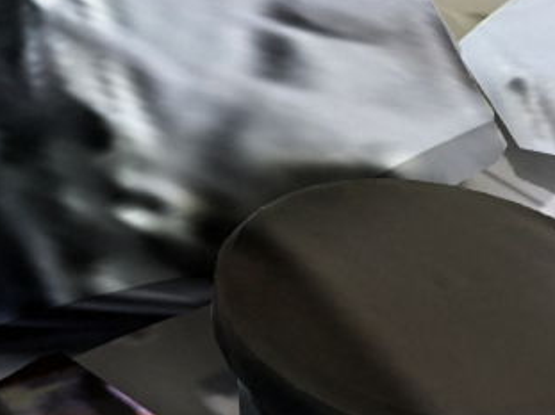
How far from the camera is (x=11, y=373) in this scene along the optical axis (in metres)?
0.147

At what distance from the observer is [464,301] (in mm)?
136

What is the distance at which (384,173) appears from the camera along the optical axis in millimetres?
173

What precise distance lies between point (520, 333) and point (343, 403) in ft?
0.095

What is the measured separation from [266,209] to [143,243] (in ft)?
0.071

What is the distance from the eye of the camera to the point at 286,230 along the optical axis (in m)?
0.147

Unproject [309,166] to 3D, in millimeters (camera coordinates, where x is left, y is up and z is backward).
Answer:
(-5, 6, -163)

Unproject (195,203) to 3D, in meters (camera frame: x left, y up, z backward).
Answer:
(0.012, 0.000, -0.146)

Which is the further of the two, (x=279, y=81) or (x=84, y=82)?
(x=279, y=81)

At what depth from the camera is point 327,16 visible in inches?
7.89

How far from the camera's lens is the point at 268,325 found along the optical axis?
4.97 inches

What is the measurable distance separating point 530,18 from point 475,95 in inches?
5.97

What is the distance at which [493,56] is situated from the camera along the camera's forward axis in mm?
321

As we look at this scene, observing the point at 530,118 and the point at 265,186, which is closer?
the point at 265,186

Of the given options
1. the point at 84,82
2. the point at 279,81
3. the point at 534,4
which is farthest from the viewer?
the point at 534,4

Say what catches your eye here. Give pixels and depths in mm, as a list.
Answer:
- dark round container [397, 389]: 118 mm

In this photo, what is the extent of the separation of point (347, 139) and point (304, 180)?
0.014 meters

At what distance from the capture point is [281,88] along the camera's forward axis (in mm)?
171
